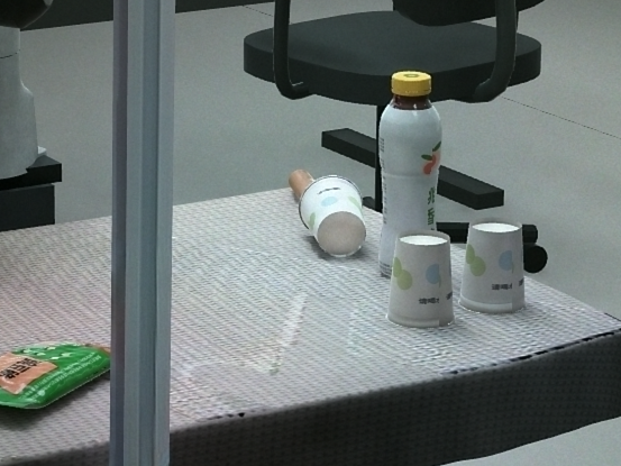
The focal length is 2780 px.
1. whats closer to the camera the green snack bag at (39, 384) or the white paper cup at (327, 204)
The green snack bag is nearer.
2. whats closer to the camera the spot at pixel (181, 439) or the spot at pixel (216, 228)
The spot at pixel (181, 439) is nearer.
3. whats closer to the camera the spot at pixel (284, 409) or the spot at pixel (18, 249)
The spot at pixel (284, 409) is nearer.
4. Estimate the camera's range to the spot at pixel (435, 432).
Estimated at 8.7 feet.
